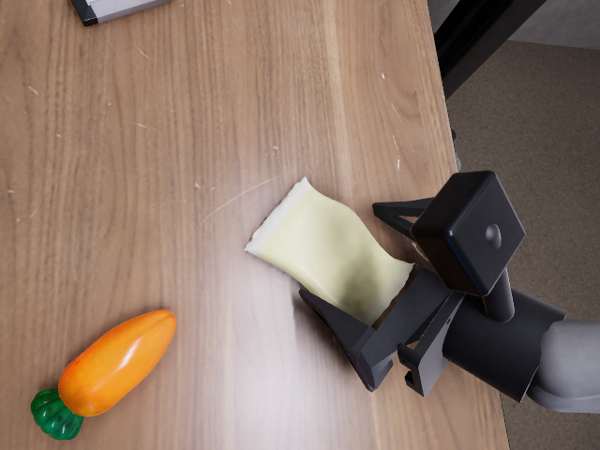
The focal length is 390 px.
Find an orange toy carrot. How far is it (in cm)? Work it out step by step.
Position in the image: (126, 348)
Edge pixels: (87, 348), (126, 394)
Size in the image = sqrt((126 - 87)**2 + (394 - 348)**2) = 60 px
Real size ~ 3.7 cm
Depth = focal length * real size / size in the image = 390 * 3.7 / 60 = 24.1 cm
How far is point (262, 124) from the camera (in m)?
0.336
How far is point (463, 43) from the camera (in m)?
0.854
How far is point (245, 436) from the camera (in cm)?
26.9
